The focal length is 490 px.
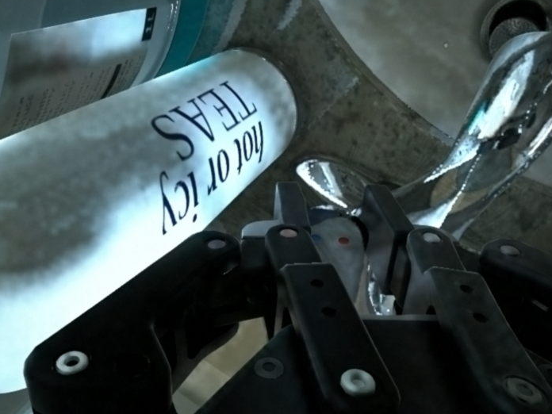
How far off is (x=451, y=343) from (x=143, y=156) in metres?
0.123

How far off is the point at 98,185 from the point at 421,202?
0.150 m

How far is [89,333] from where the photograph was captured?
0.286 feet

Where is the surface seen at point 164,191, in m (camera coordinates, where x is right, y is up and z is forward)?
(-0.040, 0.006, 0.177)

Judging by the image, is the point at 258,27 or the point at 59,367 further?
the point at 258,27

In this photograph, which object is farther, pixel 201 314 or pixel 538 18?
pixel 538 18

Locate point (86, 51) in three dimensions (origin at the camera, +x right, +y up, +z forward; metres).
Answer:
(-0.084, 0.069, 0.217)

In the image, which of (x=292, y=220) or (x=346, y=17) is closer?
(x=292, y=220)

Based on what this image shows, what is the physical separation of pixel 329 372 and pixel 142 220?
10.6 cm

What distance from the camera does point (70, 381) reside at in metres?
0.077

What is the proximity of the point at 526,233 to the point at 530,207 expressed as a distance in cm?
1.7

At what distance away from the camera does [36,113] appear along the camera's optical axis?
212 millimetres

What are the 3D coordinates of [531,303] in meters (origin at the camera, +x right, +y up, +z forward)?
(0.067, -0.025, 0.130)

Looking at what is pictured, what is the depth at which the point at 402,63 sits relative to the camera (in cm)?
35.2

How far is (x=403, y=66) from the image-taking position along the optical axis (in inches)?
13.74

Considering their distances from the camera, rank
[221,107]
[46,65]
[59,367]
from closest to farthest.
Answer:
[59,367], [46,65], [221,107]

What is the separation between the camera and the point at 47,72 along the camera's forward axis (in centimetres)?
20.1

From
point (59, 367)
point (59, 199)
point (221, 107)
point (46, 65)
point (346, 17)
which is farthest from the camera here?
point (346, 17)

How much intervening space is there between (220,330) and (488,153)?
0.135 meters

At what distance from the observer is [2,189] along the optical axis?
0.436 feet

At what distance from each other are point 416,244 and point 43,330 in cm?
10.1

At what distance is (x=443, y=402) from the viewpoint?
3.21 inches

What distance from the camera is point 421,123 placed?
0.294 meters
